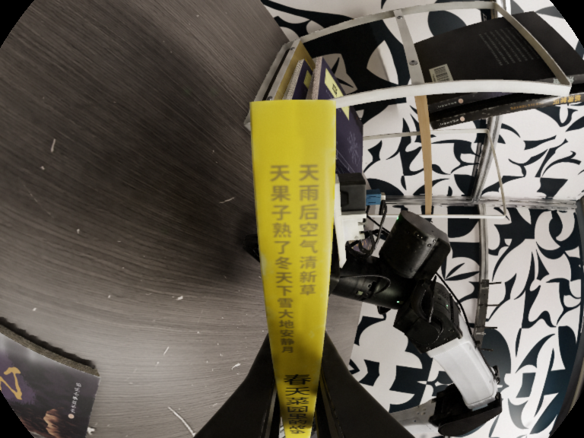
* **extra camera distance the wooden shelf at (378, 94) compared to the yellow book at (306, 182) (m):** 0.14
* **deeper of the spot at (194, 351) and the spot at (283, 165):** spot at (194, 351)
* **the spot at (210, 265) ↔ the wooden shelf at (378, 94) distance (m):** 0.24
* **camera-to-spot at (96, 218) distance (m):** 0.14
* **camera-nearest of the spot at (460, 84) and the spot at (211, 115):** spot at (460, 84)
* **true distance the spot at (101, 255) to the spot at (283, 165) (m):** 0.19
* **the spot at (210, 265) range from camera (m):** 0.23
